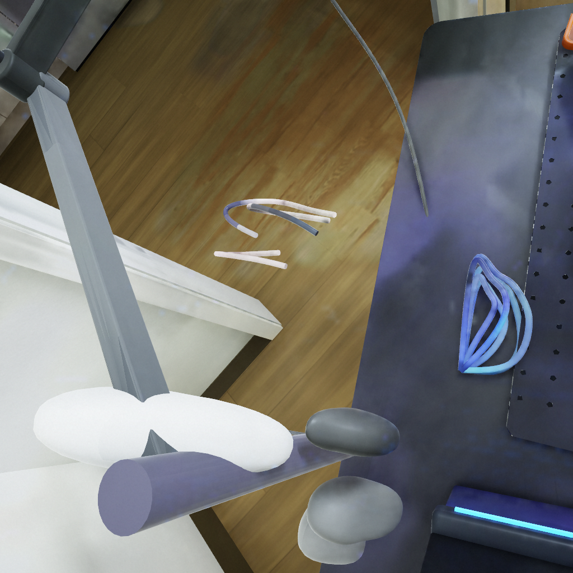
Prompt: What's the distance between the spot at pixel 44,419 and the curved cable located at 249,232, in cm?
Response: 38.7

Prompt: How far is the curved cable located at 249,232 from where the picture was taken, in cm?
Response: 53.8

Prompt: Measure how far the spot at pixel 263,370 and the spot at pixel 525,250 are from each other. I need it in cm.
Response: 98.7

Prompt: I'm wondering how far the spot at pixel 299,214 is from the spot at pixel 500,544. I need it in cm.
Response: 36.1

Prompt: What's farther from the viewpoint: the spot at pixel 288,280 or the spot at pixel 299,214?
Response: spot at pixel 288,280

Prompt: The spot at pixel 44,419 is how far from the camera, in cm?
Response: 17.3

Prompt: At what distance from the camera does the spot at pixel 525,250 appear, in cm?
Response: 47.1

